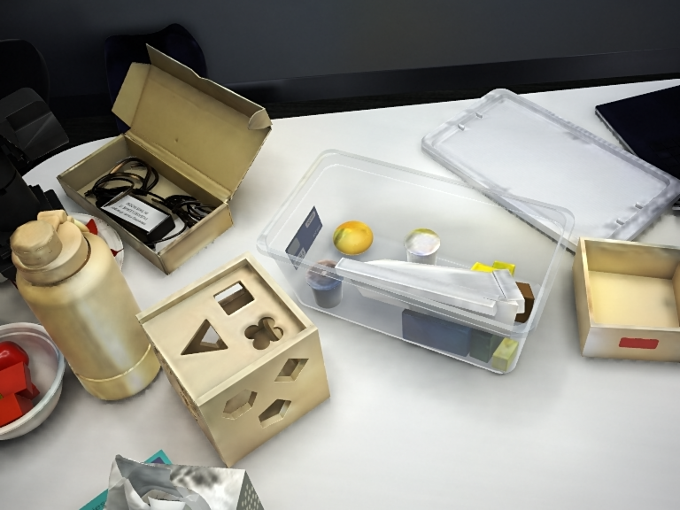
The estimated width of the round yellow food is 0.054 metres.
